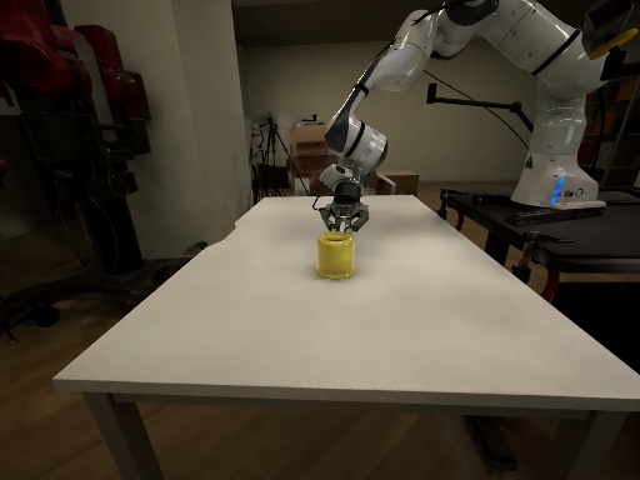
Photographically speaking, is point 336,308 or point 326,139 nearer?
point 336,308

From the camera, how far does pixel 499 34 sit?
2.287 ft

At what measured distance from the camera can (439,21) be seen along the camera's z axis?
2.307ft

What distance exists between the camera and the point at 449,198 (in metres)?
1.076

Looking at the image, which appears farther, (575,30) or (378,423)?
(378,423)

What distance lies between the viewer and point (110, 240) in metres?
1.557

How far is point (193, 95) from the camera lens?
1780mm

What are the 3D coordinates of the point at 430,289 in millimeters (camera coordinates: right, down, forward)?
(233, 104, 570)

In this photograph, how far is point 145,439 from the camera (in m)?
0.476

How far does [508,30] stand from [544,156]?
33.6 cm

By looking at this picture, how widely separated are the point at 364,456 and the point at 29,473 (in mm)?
1133

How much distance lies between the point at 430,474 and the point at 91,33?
243.8 cm

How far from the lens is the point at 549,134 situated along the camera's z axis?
723 millimetres

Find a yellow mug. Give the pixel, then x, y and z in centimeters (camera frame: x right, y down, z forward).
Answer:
(336, 254), at (3.7, 3.2, 59.6)

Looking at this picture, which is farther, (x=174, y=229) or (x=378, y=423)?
(x=174, y=229)

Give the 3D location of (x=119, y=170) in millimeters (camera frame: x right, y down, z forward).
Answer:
(-1118, -387, 1510)

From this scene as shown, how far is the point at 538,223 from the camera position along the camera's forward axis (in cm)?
72.1

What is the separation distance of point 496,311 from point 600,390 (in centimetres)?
16.7
